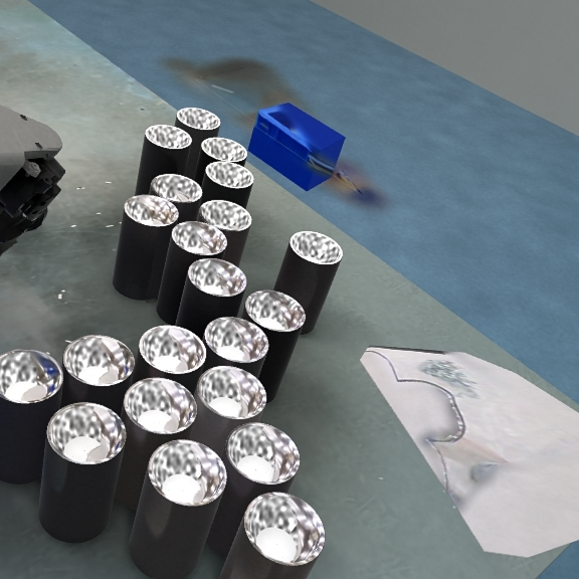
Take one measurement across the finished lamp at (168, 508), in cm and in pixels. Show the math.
True size ≈ 8.7 cm
Edge pixels: (138, 501), (213, 519)
Apparent size = √((213 - 138)² + (519 - 501)²) = 77 px
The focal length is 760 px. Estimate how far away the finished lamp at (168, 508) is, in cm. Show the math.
Depth = focal length × true size / apparent size = 760 × 8.7 / 77 = 85.9 cm
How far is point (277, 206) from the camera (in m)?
1.609
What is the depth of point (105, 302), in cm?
126.7
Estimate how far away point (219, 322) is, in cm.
104.9
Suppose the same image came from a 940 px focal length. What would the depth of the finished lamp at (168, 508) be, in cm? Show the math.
Depth = focal length × true size / apparent size = 940 × 8.7 / 77 = 106.2 cm
